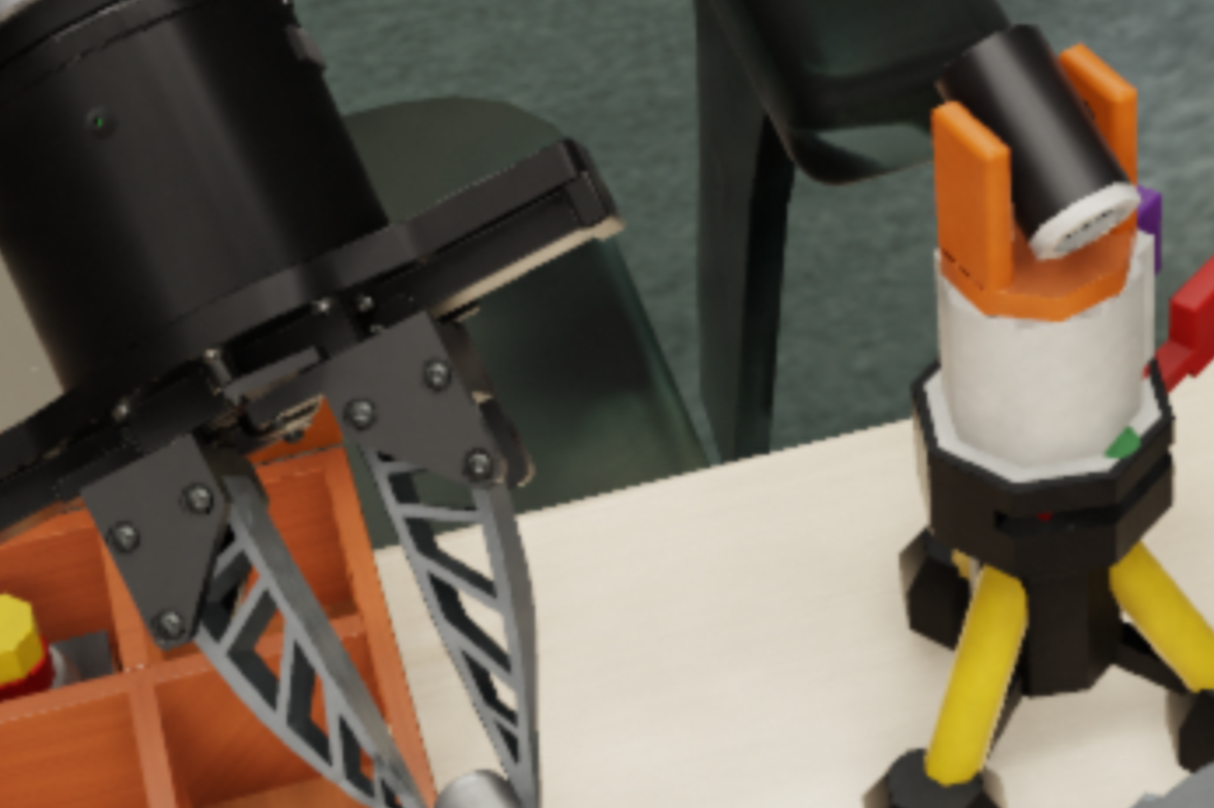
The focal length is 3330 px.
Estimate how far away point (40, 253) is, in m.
0.582
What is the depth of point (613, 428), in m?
1.147
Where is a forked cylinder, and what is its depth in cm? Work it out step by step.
Location: (1068, 257)
Endpoints: (1038, 24), (1049, 464)
Span in the image = √((1049 - 1038)² + (464 - 24)²) = 440 px
True span ≈ 9.9 cm
Depth = focal length × true span / span in the image = 3330 × 9.9 / 440 = 74.9 cm
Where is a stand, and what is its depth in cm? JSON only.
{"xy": [1023, 557], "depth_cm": 75.0}
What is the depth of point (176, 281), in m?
0.572
